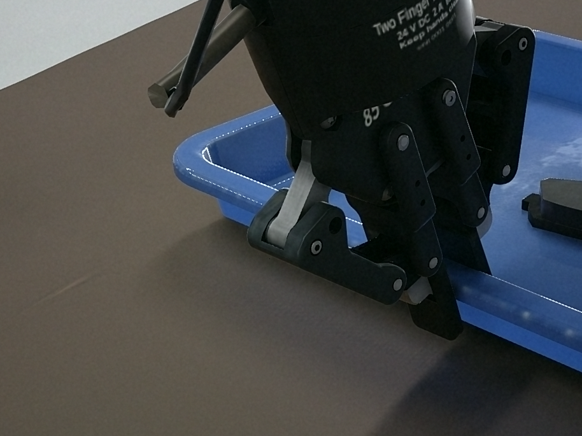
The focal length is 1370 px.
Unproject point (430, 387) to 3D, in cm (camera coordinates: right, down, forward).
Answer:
(5.4, 6.6, 53.1)

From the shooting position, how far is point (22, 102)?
0.829m

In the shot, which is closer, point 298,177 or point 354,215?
point 298,177

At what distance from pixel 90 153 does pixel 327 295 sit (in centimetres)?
21.5

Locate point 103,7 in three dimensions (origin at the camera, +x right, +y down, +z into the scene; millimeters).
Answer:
(-134, -151, 980)

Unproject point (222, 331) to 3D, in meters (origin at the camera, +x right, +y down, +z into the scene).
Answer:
(-0.029, 0.048, 0.583)

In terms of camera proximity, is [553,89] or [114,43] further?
[114,43]

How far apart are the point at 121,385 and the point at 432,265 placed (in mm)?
145

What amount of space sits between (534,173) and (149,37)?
33.3 cm

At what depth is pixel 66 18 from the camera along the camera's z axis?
966 mm

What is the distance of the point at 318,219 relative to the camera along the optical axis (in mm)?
446

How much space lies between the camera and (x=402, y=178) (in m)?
0.462

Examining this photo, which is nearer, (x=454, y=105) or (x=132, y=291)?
(x=454, y=105)

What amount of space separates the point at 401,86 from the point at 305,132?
38 mm

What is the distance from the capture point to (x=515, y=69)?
1.625 ft

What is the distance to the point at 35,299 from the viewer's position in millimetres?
624

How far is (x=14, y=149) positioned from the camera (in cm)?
76.8

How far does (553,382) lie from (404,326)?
7.2 cm

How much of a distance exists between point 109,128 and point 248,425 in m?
0.306

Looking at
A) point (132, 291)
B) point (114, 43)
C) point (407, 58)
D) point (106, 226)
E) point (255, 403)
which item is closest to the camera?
point (407, 58)

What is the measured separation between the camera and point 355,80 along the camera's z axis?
0.421 meters

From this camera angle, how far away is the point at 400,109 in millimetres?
461

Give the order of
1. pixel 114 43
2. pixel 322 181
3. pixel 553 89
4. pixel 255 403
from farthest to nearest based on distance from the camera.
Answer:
1. pixel 114 43
2. pixel 553 89
3. pixel 255 403
4. pixel 322 181
